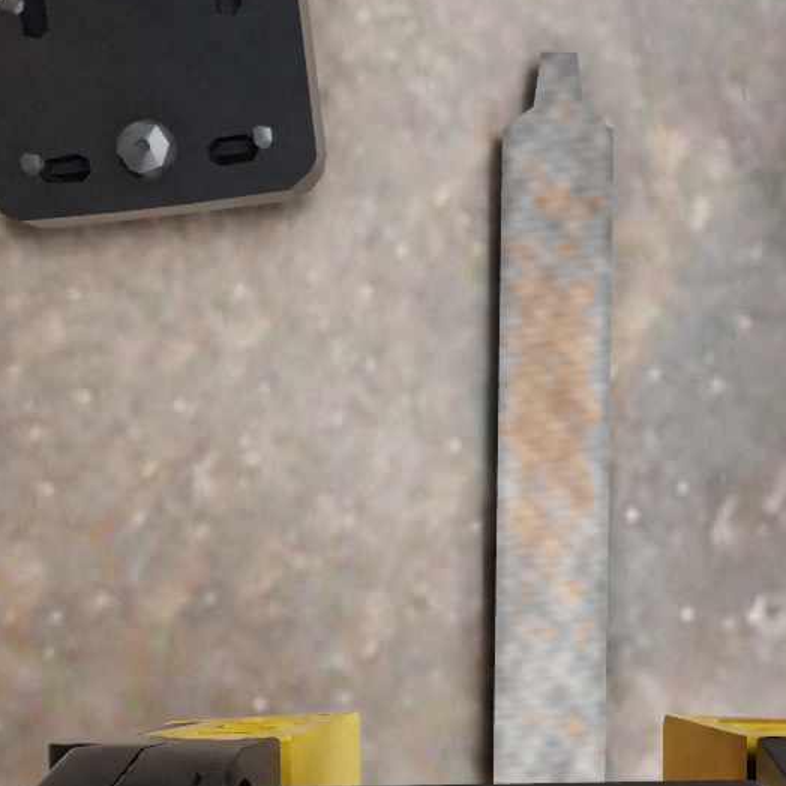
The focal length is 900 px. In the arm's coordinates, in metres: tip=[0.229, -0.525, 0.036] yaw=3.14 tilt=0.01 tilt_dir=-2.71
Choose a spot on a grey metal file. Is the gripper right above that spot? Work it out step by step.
Grey metal file: at (530, 716)
Spot straight below the gripper: (507, 675)
Error right in the picture ≈ 0.005 m
Error up in the picture ≈ -0.009 m
Picture right, in the arm's axes = (cos(yaw), sin(yaw)) = (cos(3.14), sin(3.14)) = (-1.000, 0.002)
Picture up, in the arm's axes = (-sin(yaw), cos(yaw)) = (-0.002, -1.000)
Move = error right × picture right + error up × picture up = 0.005 × (-1.000, 0.002) + (-0.009) × (-0.002, -1.000) = (-0.005, 0.009) m
New position = tip + move = (0.229, -0.525) + (-0.005, 0.009) = (0.224, -0.516) m
Length of the move = √((-0.005)² + 0.009²) = 0.010 m
Lined up (within 0.02 m)? 0.010 < 0.02, so yes
